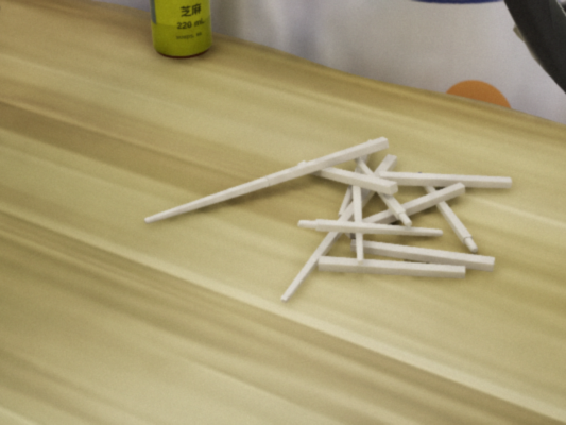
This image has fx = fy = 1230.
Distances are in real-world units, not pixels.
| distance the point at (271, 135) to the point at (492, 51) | 16.9 cm |
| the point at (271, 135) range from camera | 85.8 cm |
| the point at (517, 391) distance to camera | 63.0 cm |
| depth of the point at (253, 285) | 71.2 cm |
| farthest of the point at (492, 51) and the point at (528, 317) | the point at (492, 51) |
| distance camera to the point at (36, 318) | 69.0 cm |
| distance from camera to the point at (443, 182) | 78.6 cm |
